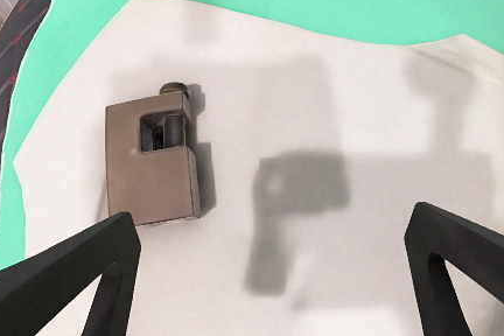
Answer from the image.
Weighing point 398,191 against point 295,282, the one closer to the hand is point 295,282.
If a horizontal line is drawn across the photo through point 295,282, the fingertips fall above it.
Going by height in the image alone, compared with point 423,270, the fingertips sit higher.
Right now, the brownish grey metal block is 8 cm from the gripper tips.
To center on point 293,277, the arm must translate right.
